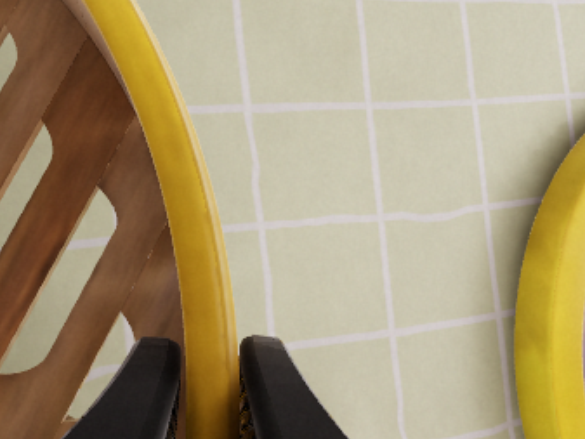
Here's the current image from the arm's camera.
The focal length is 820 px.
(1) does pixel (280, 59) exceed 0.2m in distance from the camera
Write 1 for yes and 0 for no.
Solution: 1
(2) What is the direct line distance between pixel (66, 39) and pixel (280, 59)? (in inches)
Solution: 5.4in
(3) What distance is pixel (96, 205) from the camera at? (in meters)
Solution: 0.238m
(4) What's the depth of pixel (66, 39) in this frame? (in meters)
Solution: 0.141m
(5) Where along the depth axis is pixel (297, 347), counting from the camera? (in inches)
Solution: 10.6in
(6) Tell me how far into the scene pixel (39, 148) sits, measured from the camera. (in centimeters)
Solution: 23.1cm
